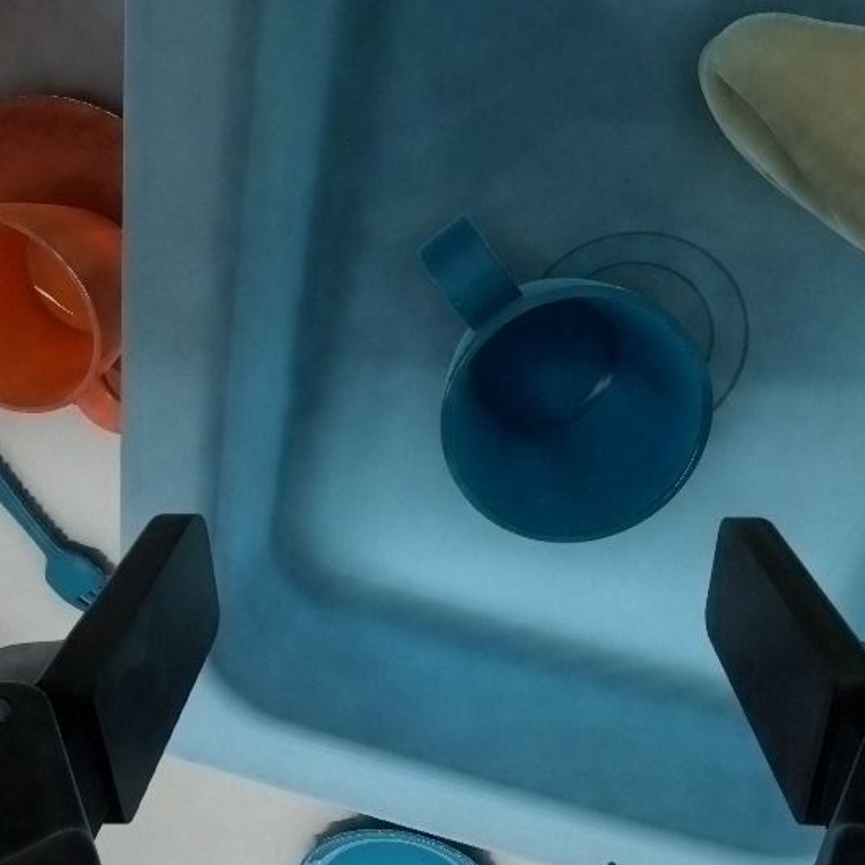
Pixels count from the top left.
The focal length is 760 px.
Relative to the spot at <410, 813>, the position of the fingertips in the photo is higher.
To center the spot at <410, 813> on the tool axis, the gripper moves 1.2 cm to the left and 10.4 cm down.
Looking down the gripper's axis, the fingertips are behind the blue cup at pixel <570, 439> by 7.2 cm.
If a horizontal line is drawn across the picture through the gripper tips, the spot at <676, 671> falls below it.
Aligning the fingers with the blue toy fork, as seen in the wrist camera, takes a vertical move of 10.7 cm down.
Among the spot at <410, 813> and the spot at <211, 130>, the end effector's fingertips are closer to the spot at <211, 130>.
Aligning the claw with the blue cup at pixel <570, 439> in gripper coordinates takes 3.0 cm to the right and 1.7 cm down.
